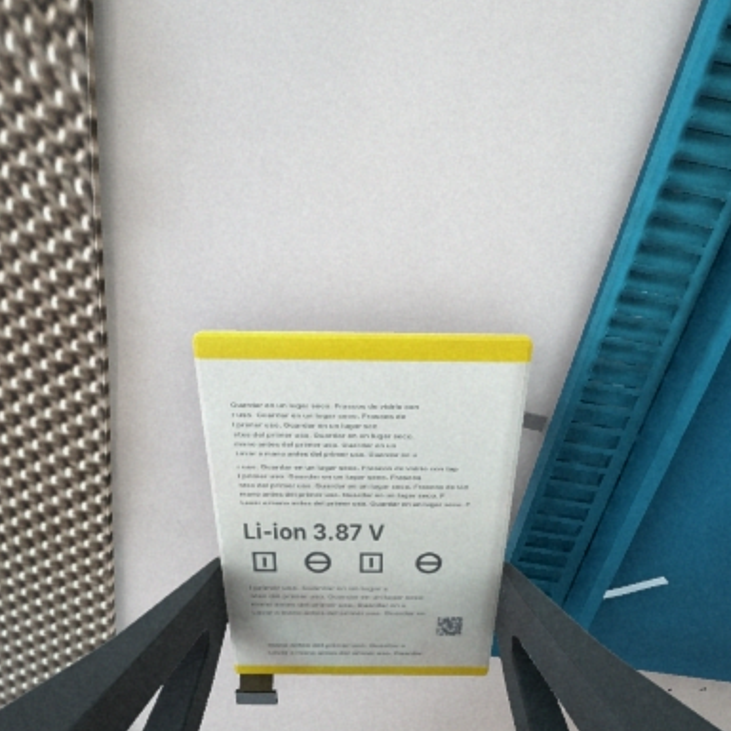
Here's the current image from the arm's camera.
Input: 10 centimeters wide hole, the white battery pass or not
Output: yes
